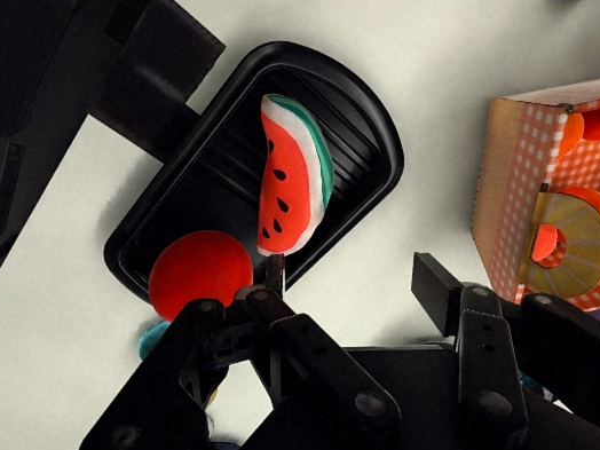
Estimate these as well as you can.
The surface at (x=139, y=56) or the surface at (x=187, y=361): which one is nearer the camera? The surface at (x=187, y=361)
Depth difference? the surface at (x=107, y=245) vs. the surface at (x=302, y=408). 0.186 m
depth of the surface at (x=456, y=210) 0.330 m
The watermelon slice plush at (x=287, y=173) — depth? 0.233 m
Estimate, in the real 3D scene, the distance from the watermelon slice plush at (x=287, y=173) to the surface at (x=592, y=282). 0.203 m
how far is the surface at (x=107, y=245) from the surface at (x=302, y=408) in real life 0.243 m
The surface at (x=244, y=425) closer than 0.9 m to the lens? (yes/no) Yes
